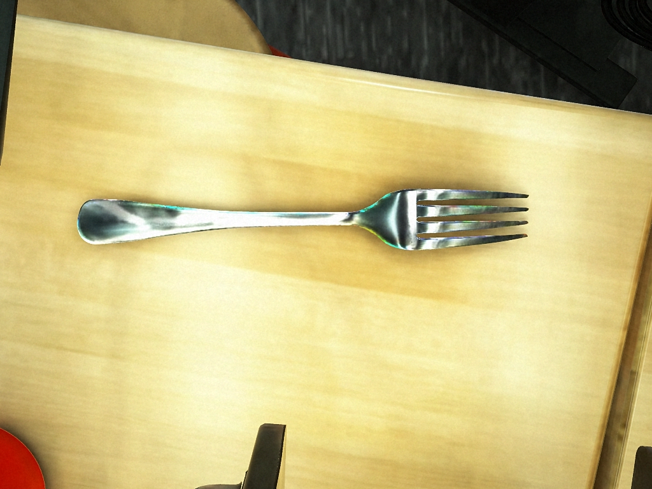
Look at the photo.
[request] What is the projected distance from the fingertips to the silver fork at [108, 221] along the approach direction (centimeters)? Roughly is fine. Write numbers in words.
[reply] eleven centimetres
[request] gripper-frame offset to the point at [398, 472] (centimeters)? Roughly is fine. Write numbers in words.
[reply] left: zero centimetres, then down: seven centimetres, then forward: eleven centimetres
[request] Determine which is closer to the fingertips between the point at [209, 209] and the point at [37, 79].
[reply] the point at [209, 209]
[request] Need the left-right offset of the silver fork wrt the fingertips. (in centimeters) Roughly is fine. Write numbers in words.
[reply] left: fourteen centimetres
